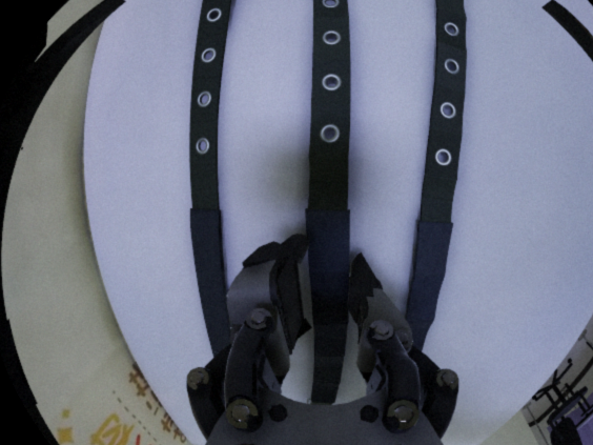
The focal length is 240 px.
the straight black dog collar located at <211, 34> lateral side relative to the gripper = Left.
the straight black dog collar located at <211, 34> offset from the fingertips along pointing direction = 0.044 meters.
